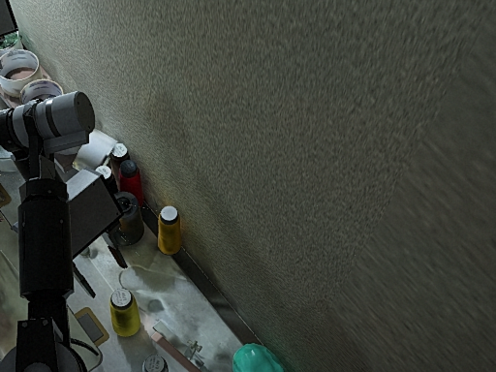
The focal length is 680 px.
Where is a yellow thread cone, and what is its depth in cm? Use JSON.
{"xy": [127, 312], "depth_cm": 111.2}
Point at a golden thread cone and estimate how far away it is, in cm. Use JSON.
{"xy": [167, 219], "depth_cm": 118.5}
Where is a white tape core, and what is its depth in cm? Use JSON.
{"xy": [11, 86], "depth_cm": 133.4}
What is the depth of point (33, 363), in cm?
66.2
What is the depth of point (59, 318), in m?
0.805
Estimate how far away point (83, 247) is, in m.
1.002
